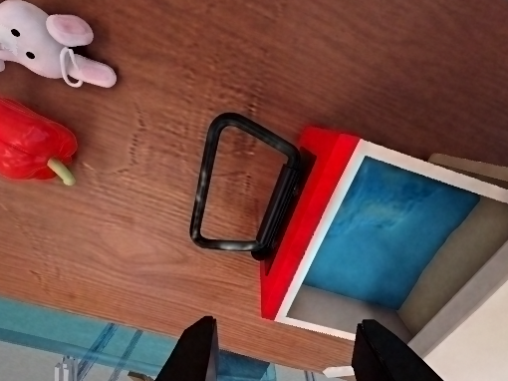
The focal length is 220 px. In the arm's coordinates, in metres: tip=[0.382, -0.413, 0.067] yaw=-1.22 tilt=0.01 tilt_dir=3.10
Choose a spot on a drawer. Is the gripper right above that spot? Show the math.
Drawer: pixel (281, 256)
Where the gripper would land: (273, 247)
Error right in the image ≈ 0.003 m
Error up in the image ≈ 0.003 m
Image right, in the arm's axes = (cos(yaw), sin(yaw)) = (cos(-1.22), sin(-1.22)) = (0.344, -0.939)
Image up, in the arm's axes = (-sin(yaw), cos(yaw)) = (0.939, 0.344)
Move = error right * image right + error up * image up = 0.003 * (0.344, -0.939) + 0.003 * (0.939, 0.344) = (0.004, -0.002) m
Target = tip + move = (0.382, -0.413) + (0.004, -0.002) = (0.386, -0.415) m
Length of the move = sqrt(0.004^2 + (-0.002)^2) = 0.004 m
Lined up (within 0.02 m)? 0.004 < 0.02, so yes
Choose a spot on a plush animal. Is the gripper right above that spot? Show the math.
Plush animal: pixel (21, 30)
Where the gripper would land: (273, 247)
Error right in the image ≈ -0.148 m
Error up in the image ≈ 0.126 m
Image right, in the arm's axes = (cos(yaw), sin(yaw)) = (cos(-1.22), sin(-1.22)) = (0.344, -0.939)
Image up, in the arm's axes = (-sin(yaw), cos(yaw)) = (0.939, 0.344)
Move = error right * image right + error up * image up = -0.148 * (0.344, -0.939) + 0.126 * (0.939, 0.344) = (0.067, 0.182) m
Target = tip + move = (0.382, -0.413) + (0.067, 0.182) = (0.449, -0.231) m
Length of the move = sqrt(0.067^2 + 0.182^2) = 0.194 m
Lined up (within 0.02 m)? 0.194 >= 0.02, so no
